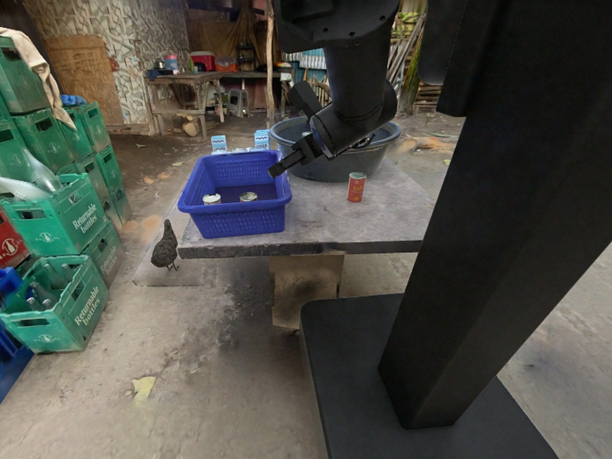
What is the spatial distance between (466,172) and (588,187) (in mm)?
139

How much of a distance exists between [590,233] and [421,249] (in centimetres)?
24.1

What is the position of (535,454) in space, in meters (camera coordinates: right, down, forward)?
(0.559, 0.567, 0.774)

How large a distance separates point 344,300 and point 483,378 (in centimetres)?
54.0

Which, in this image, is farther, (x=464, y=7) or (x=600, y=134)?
(x=464, y=7)

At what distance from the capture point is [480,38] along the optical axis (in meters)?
0.41

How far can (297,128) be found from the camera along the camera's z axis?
1.26 m

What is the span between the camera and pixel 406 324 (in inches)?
27.92

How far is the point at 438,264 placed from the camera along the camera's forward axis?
0.57 metres

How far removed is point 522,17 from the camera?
1.234ft

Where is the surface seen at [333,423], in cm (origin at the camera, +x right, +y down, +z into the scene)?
(6.2, 54.5, 76.8)

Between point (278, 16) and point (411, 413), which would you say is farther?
point (411, 413)

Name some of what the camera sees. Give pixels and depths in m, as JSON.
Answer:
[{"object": "small can", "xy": [354, 178], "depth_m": 0.857}, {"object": "hen", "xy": [166, 247], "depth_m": 1.418}]

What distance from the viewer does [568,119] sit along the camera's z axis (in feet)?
1.11

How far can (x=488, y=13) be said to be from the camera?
399 mm

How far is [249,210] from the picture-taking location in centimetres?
67.4

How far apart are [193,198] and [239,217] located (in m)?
0.17

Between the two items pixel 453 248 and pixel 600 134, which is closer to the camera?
pixel 600 134
